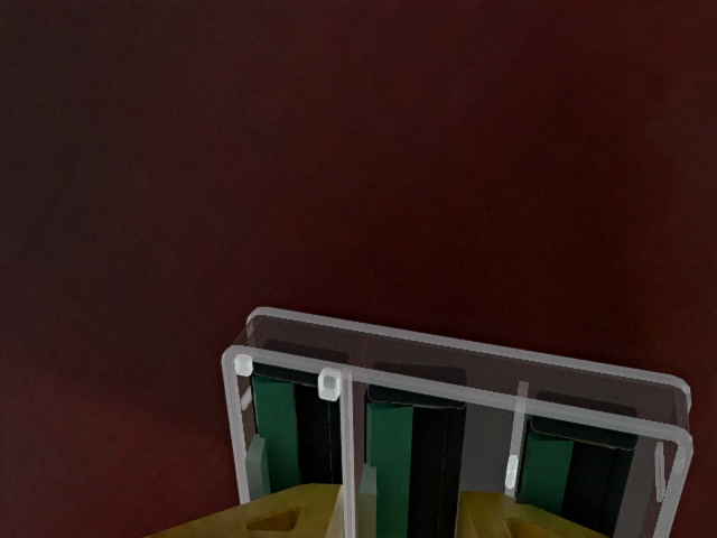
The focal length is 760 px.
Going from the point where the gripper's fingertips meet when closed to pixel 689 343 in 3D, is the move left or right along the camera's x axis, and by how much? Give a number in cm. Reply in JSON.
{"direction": "right", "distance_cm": 3.0}

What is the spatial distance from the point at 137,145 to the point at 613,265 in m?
0.054

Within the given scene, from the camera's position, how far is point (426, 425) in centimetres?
8.7

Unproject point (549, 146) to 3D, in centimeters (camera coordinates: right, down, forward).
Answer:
(1.8, -1.2, 7.2)

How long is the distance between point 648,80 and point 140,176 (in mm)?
56

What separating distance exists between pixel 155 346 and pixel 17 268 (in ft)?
0.071

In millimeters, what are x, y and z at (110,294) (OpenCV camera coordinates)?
(-33, 3, 100)

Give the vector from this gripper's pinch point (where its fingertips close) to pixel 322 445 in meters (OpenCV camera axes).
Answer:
(-0.009, -0.009, 0.000)

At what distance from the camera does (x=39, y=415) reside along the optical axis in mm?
118

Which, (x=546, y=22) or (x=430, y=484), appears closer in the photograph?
(x=546, y=22)

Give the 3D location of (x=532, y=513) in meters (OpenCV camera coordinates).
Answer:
(0.019, 0.027, 0.083)

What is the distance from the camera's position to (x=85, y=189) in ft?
0.304

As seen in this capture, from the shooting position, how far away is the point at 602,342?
0.268ft

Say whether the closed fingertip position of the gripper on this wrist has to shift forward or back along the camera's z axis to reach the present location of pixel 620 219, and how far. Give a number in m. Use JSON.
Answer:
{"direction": "back", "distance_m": 0.021}

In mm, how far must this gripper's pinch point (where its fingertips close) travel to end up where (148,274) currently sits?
44

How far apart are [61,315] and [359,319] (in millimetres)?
44

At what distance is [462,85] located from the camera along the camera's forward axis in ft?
0.236

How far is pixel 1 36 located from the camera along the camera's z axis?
0.085 meters

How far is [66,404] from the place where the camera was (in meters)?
0.115

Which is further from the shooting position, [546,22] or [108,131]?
[108,131]

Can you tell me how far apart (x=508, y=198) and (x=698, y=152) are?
0.018 m

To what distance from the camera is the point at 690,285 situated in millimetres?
75

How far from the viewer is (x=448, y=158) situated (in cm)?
7.6

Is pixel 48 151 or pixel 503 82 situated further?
pixel 48 151
